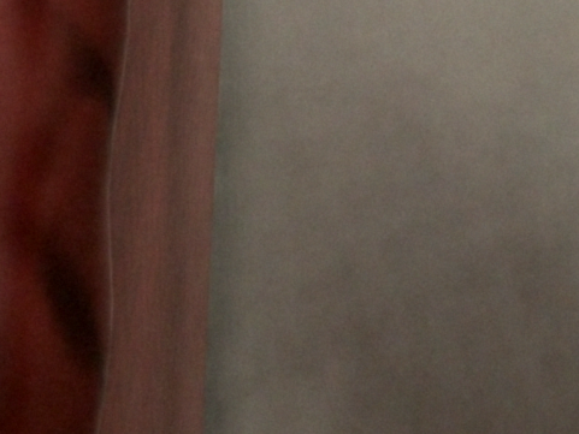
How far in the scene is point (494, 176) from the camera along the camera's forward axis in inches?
11.01

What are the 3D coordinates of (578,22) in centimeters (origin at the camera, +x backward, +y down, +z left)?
(-28.3, -3.2, -4.7)

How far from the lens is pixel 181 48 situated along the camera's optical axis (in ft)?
0.652

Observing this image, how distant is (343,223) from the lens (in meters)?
0.280

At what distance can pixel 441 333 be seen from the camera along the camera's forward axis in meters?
0.275

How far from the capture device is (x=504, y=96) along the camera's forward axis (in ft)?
0.925

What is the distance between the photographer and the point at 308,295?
278 millimetres

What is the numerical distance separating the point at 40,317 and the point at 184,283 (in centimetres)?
12.1

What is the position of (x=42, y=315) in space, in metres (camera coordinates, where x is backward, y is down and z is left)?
(-0.100, 0.005, 0.014)

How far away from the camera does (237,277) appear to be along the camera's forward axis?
0.919 ft

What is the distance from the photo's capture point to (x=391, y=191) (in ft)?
0.920

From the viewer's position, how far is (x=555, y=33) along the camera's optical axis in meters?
0.283

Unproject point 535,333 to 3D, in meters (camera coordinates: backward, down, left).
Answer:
(-0.274, 0.018, -0.038)
